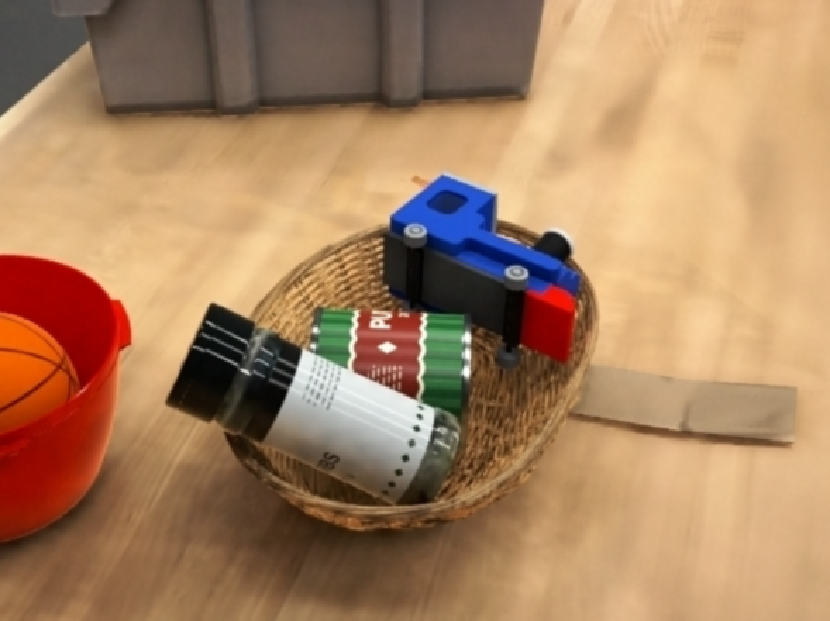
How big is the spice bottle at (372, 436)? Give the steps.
Actual span: about 9.9 cm
Opposite edges: (235, 374), (449, 471)
Span in the image = sqrt((449 - 235)^2 + (471 - 374)^2) = 235 px
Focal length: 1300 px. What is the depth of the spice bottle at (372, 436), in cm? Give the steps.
Depth = focal length * actual span / span in the image = 1300 * 9.9 / 235 = 54.8 cm
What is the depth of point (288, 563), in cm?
58.6
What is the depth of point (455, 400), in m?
0.59
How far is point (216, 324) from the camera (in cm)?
55.1
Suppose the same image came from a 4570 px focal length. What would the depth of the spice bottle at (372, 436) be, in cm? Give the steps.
Depth = focal length * actual span / span in the image = 4570 * 9.9 / 235 = 192.5 cm
